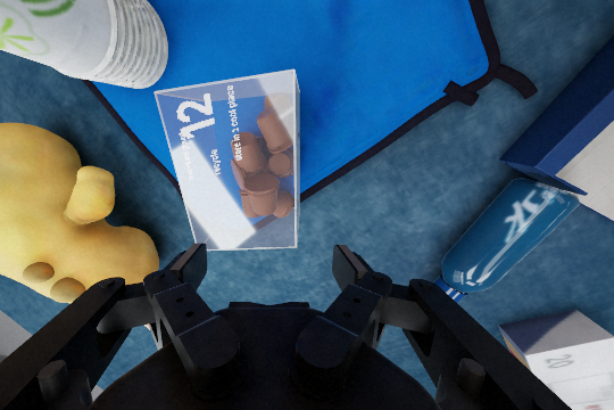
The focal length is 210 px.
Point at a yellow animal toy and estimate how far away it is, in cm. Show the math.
Pixel: (13, 189)
Edge pixels: (0, 273), (66, 140)
Size in pixels = √((66 − 0)² + (273 − 140)²) = 148 px
Actual size ≈ 13.1 cm
Depth = focal length × actual size ÷ size in pixels = 210 × 13.1 ÷ 148 = 18.6 cm
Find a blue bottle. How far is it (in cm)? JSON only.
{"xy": [486, 252], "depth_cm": 18.5}
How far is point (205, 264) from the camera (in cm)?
13.9
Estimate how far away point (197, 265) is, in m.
0.12
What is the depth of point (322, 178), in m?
0.21
